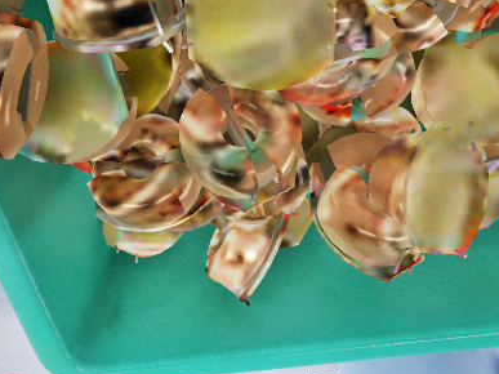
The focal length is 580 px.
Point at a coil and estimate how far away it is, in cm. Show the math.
Position in the image: (364, 236)
Opposite edges: (331, 175), (391, 279)
Span in the image = √((391 - 331)² + (279 - 175)²) = 120 px
Real span ≈ 3.2 cm
Depth = focal length · real span / span in the image = 580 · 3.2 / 120 = 15.5 cm
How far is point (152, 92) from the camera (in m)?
0.150
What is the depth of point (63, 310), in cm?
18.5
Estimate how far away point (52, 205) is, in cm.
17.8
